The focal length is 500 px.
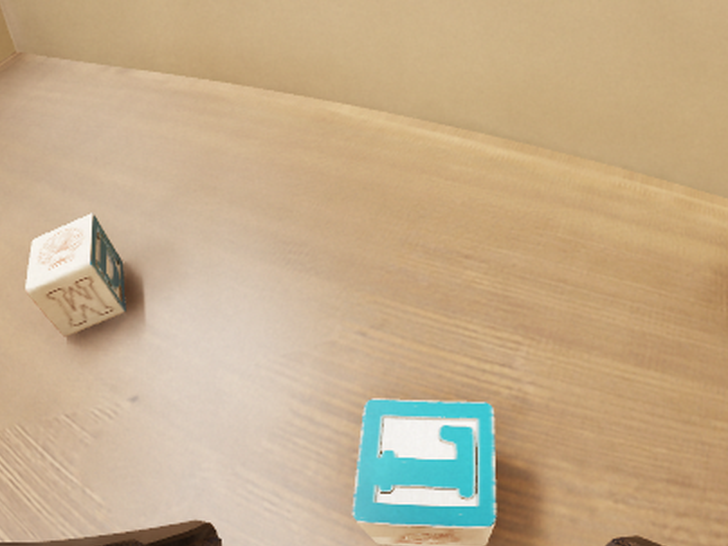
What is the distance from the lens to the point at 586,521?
114mm

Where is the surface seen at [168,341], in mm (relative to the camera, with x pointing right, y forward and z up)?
(-71, 173, -25)

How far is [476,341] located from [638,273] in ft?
0.22

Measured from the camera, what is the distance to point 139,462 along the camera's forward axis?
0.471 ft

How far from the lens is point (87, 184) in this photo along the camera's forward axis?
0.24 meters

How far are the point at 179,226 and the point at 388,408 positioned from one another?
140 millimetres

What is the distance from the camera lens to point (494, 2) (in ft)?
0.58

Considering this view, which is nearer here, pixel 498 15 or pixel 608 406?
pixel 608 406

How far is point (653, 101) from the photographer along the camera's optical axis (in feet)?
0.56

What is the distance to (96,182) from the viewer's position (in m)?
0.24

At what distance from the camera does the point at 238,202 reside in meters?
0.22

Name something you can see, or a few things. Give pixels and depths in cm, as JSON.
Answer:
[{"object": "white block", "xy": [83, 296], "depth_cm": 16.9}]

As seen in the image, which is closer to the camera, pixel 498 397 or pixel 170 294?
pixel 498 397

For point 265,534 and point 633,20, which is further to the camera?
point 633,20

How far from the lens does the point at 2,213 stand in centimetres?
24.2

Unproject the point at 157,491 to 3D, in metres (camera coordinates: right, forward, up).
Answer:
(-0.065, 0.137, -0.066)

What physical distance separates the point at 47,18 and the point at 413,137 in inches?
15.27

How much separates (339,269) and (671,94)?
14.9 centimetres
